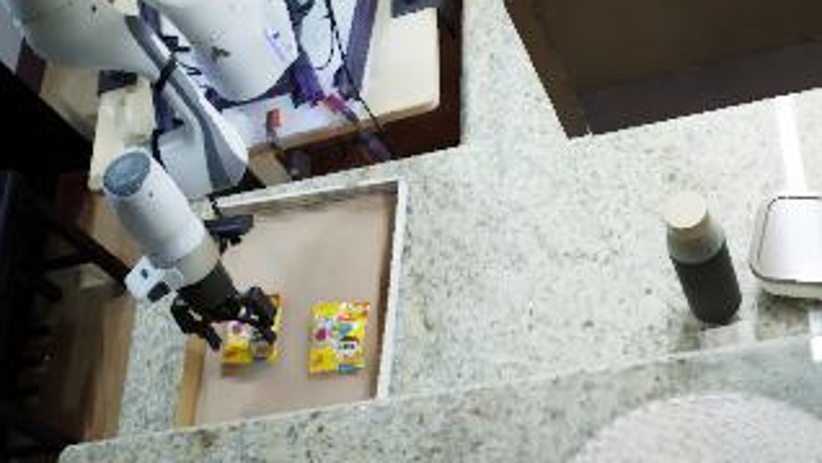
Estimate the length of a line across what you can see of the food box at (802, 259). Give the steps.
Real span ≈ 13.7 cm
Edge pixels: (796, 297), (814, 191)
Apparent span = √((814 − 796)² + (297 − 191)²) = 108 px
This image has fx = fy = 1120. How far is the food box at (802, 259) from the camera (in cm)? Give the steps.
Distance from the camera = focal length × real span ÷ apparent span = 1120 × 13.7 ÷ 108 = 142.1 cm
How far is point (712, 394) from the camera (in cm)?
129.7
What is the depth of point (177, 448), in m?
1.52
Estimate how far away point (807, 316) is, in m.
1.43
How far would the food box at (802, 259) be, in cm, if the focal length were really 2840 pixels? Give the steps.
Distance from the camera = focal length × real span ÷ apparent span = 2840 × 13.7 ÷ 108 = 360.3 cm
